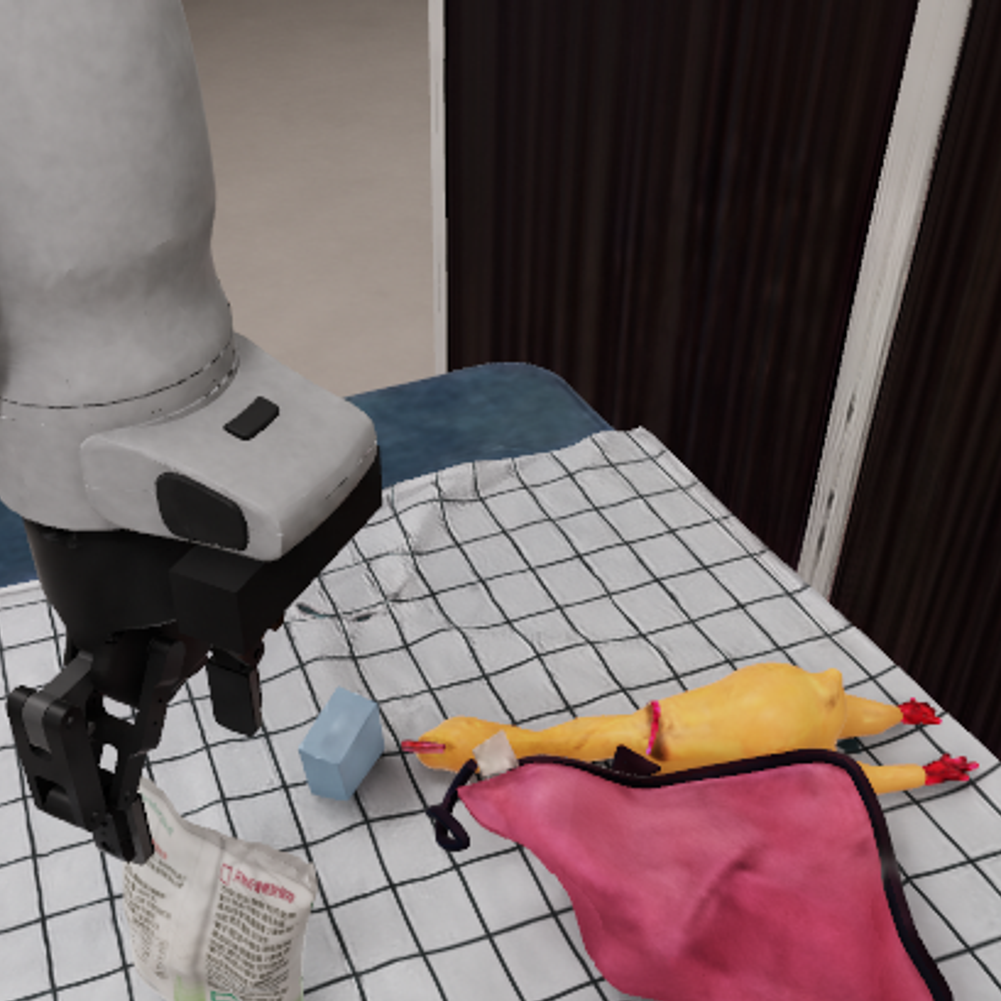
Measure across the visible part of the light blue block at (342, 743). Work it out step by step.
True span: about 6.9 cm
Edges: (310, 792), (372, 700)
Span in pixels = sqrt((372 - 310)^2 + (792 - 700)^2) = 111 px
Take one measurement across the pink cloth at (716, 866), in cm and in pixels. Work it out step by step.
True span: about 23.2 cm
Edges: (457, 772), (922, 942)
Span in pixels = sqrt((922 - 457)^2 + (942 - 772)^2) = 495 px
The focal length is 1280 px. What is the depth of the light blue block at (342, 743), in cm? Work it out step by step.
Depth = focal length * true span / span in pixels = 1280 * 6.9 / 111 = 79.6 cm
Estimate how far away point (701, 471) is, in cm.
148.1
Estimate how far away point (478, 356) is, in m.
1.608
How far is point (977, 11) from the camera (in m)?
1.060
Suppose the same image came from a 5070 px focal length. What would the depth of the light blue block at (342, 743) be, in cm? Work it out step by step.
Depth = focal length * true span / span in pixels = 5070 * 6.9 / 111 = 315.2 cm
